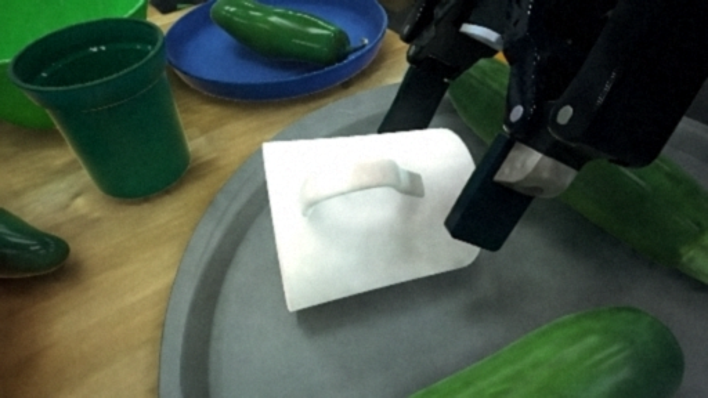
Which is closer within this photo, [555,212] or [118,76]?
[118,76]

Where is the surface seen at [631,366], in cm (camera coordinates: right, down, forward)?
(8.7, 5.3, 14.4)

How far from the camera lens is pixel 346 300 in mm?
212

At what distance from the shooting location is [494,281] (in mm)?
214

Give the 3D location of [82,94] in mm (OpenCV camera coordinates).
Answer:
(-125, -48, 211)

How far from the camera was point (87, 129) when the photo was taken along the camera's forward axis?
0.230m

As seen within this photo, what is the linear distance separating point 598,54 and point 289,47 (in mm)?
264

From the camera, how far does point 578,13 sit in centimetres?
14.6

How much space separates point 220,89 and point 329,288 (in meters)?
0.207

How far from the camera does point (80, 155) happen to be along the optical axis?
247 millimetres

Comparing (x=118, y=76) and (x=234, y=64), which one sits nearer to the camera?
(x=118, y=76)

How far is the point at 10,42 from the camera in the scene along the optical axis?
36.2 centimetres

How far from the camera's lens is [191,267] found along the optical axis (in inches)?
8.61

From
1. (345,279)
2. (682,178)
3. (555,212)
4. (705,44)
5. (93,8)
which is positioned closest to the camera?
(705,44)

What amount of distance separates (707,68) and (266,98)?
26.7 cm

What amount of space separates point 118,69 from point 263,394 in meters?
0.209

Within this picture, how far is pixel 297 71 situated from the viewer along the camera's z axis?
363mm
